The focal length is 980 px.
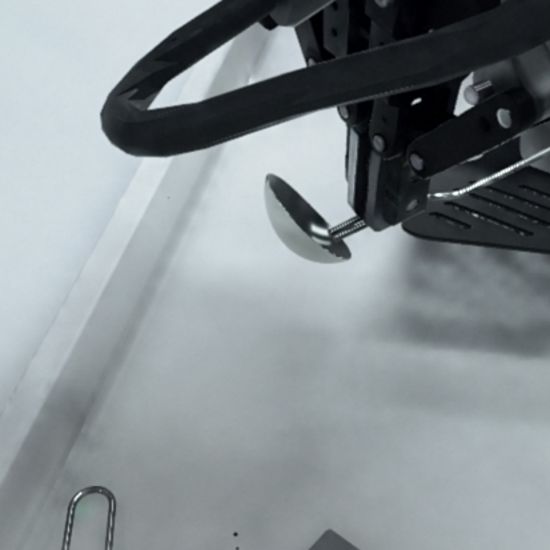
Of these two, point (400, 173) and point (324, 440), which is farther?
point (324, 440)

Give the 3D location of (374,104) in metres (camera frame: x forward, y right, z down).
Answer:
(0.290, 0.030, -0.051)

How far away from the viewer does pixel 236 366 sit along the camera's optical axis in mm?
380

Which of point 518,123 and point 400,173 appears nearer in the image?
point 518,123

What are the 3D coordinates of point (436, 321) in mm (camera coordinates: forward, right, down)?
(388, 65, 19)

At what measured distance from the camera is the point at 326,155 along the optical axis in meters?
0.459

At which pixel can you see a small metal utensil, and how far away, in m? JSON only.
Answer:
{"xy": [290, 204], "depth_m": 0.333}

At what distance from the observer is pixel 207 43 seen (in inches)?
5.17

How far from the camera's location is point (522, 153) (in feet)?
1.482

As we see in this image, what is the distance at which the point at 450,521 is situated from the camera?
33.1 cm

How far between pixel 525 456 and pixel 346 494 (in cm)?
6.5

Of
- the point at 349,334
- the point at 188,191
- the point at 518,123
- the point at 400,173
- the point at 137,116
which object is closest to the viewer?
the point at 137,116

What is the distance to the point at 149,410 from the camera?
0.369m

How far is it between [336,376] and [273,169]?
12.1 centimetres

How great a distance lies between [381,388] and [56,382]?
0.118 metres

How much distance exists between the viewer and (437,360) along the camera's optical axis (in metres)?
0.376

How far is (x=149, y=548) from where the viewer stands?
33.3 cm

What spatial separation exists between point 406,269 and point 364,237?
1.01 inches
